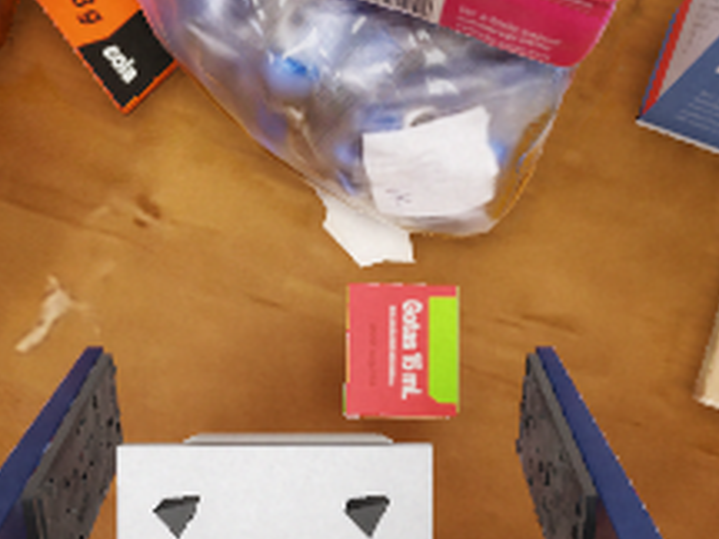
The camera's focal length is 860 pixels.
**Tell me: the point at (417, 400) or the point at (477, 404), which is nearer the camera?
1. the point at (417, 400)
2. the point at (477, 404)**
1.

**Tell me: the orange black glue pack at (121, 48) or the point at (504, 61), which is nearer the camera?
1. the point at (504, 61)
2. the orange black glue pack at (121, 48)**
1.

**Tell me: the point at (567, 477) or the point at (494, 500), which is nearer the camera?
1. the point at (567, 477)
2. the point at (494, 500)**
1.

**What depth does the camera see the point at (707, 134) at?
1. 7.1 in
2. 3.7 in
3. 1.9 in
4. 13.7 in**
4.

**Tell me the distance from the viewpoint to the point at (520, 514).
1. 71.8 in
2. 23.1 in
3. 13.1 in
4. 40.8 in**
3.

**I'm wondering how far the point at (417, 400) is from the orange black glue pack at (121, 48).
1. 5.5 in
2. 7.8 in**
2.

